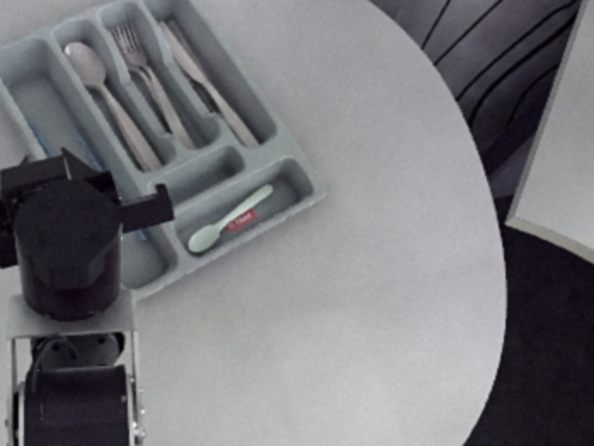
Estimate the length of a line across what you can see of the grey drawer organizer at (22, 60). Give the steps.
Actual size ≈ 35.6 cm
Opposite edges: (75, 15), (231, 248)
Apparent size = sqrt((231 - 75)^2 + (248 - 15)^2) = 280 px
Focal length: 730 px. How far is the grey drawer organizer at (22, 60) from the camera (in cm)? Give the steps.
Distance = focal length * actual size / apparent size = 730 * 35.6 / 280 = 92.8 cm
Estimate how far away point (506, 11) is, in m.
1.364
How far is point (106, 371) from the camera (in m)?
0.408
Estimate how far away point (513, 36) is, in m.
1.458
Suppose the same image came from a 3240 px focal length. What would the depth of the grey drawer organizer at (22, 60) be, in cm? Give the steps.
Distance = focal length * actual size / apparent size = 3240 * 35.6 / 280 = 411.9 cm
